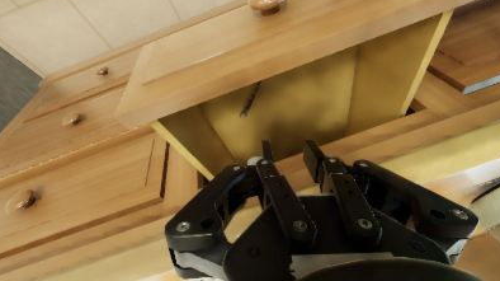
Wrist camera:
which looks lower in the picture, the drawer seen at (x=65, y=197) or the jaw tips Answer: The drawer seen at (x=65, y=197).
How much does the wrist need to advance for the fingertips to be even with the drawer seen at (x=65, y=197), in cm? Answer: 11.7 centimeters.
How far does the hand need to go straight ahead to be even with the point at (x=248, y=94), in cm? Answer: 19.2 centimeters.
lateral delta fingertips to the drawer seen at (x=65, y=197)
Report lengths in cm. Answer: 35.1 centimeters to the left.
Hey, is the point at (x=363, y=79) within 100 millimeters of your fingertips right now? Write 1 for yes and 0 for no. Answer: 0
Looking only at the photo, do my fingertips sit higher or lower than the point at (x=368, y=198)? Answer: Higher.
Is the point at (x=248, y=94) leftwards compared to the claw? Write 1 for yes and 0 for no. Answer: 1
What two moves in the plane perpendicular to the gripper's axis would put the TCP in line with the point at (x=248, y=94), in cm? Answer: 3.9 centimeters to the left, then 1.7 centimeters up.
